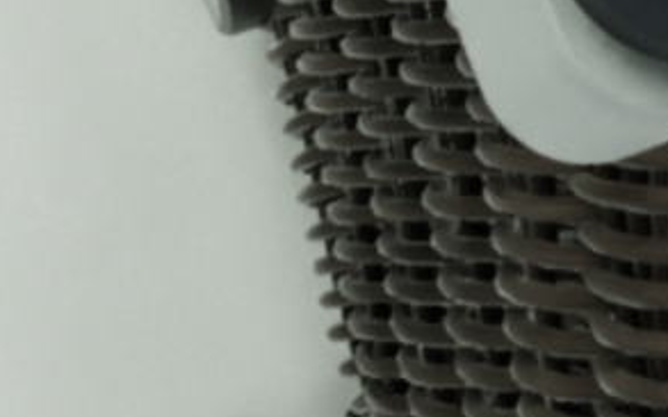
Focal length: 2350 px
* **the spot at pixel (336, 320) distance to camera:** 15.5 inches
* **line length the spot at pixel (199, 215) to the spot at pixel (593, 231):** 5.9 inches
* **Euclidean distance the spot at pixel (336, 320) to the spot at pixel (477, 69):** 8.6 inches
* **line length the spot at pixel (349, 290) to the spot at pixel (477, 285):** 1.9 inches
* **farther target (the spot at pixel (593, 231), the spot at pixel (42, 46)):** the spot at pixel (42, 46)
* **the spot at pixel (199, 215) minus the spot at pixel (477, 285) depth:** 4.3 inches
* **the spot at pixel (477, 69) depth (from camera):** 7.1 inches
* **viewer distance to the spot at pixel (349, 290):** 13.1 inches
